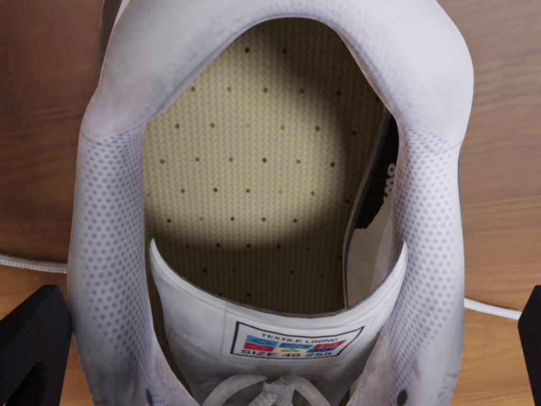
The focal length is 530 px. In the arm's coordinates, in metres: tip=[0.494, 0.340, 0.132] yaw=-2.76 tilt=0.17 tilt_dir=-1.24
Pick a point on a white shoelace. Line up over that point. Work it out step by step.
White shoelace: pixel (491, 309)
Going straight down, the gripper lands at: (284, 151)
Offset right in the picture ≈ 0.096 m
Offset up in the picture ≈ -0.087 m
Picture right, in the arm's axes = (cos(yaw), sin(yaw)) = (cos(-2.76), sin(-2.76)) = (-0.928, -0.372)
Picture up, in the arm's axes = (-sin(yaw), cos(yaw)) = (0.372, -0.928)
Move = offset right · picture right + offset up · picture up = 0.096 · (-0.928, -0.372) + (-0.087) · (0.372, -0.928) = (-0.121, 0.045) m
Target = tip + move = (0.494, 0.340) + (-0.121, 0.045) = (0.373, 0.385) m
Length of the move = √((-0.121)² + 0.045²) = 0.129 m
Lined up to begin with (within 0.02 m)? 0.129 ≥ 0.02, so no
